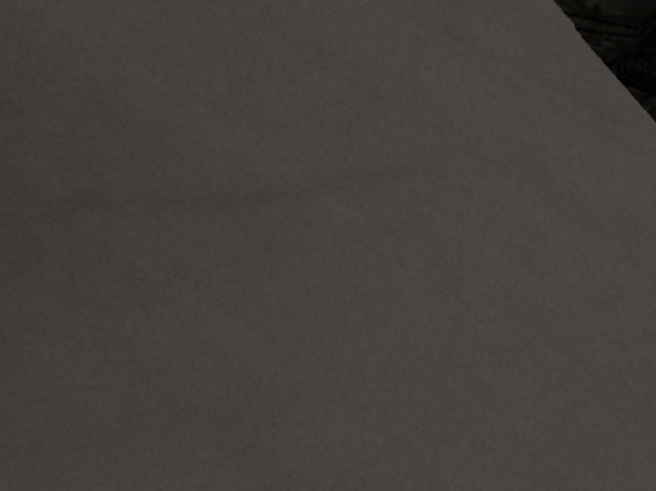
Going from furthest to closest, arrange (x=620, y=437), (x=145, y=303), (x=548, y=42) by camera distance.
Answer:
(x=548, y=42) → (x=620, y=437) → (x=145, y=303)

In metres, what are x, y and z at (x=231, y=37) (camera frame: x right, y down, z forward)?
(-0.029, -0.063, 0.273)

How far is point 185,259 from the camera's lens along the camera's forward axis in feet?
0.706

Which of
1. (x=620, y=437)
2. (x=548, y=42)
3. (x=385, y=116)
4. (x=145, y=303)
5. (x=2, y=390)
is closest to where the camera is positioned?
(x=2, y=390)

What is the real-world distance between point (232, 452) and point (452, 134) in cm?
13.5

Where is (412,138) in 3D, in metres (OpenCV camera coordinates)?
(0.025, -0.032, 0.276)

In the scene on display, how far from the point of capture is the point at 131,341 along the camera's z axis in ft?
0.643

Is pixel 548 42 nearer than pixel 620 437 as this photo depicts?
No

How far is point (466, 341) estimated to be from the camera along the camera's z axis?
0.234 meters

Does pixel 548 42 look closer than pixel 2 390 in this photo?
No

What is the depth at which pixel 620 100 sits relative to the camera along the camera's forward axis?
0.335 meters

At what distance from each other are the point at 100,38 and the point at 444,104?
0.109 metres

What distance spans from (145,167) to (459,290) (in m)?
0.087

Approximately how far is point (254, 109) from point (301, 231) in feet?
0.141

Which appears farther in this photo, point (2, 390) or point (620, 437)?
point (620, 437)

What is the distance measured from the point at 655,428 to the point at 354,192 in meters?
0.097

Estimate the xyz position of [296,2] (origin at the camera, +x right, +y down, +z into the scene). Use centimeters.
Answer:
(-1.0, -7.9, 29.7)

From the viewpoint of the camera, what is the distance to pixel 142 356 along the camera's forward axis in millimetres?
195

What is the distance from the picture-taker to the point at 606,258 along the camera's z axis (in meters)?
0.276

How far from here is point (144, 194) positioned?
222 mm

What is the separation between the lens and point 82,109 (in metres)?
0.232

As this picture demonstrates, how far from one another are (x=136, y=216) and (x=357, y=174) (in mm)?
68

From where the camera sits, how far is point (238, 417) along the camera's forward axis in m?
0.195
